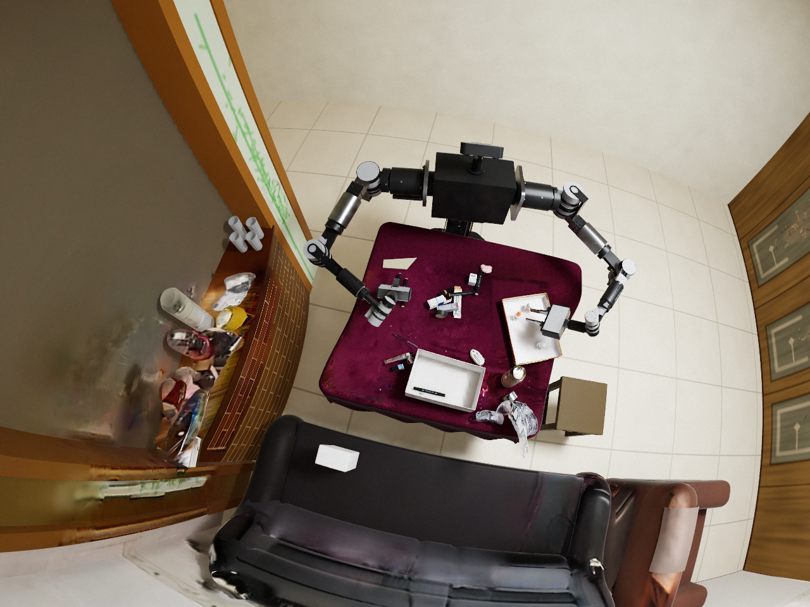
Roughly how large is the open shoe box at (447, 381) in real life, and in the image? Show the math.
True size ≈ 30.6 cm
Edge pixels: (410, 371), (479, 391)
Size in pixels = √((479 - 410)² + (391 - 371)²) = 72 px
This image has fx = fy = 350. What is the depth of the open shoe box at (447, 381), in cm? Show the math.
Distance = focal length · true size / size in pixels = 350 · 30.6 / 72 = 148.8 cm
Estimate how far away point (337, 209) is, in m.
1.333
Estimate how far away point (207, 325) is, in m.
1.456
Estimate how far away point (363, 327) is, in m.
1.584
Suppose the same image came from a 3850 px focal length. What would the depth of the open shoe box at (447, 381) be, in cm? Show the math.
Distance = focal length · true size / size in pixels = 3850 · 30.6 / 72 = 1636.2 cm
